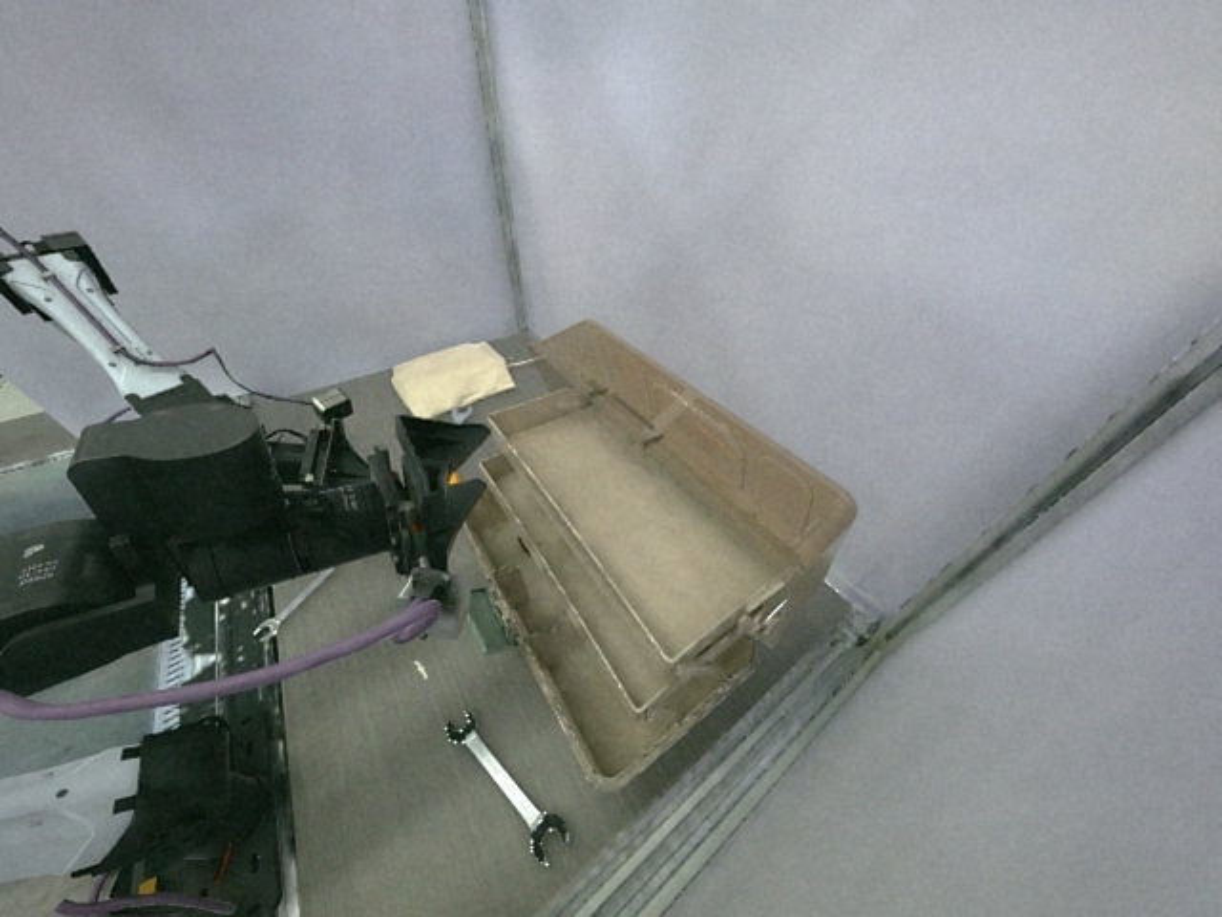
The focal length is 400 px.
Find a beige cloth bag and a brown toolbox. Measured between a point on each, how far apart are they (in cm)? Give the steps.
Beige cloth bag: pixel (428, 398), depth: about 95.9 cm
Brown toolbox: pixel (682, 593), depth: about 39.6 cm
Offset in the image plane: about 58.3 cm
Depth offset = 95.9 - 39.6 = 56.3 cm
Distance = sqrt(offset in the image plane^2 + depth offset^2) = sqrt(58.3^2 + 56.3^2) = 81.0 cm
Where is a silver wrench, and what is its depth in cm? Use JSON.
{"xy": [466, 734], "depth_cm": 46.8}
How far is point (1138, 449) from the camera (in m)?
0.310
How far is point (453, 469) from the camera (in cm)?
31.7
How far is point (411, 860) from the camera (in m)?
0.397
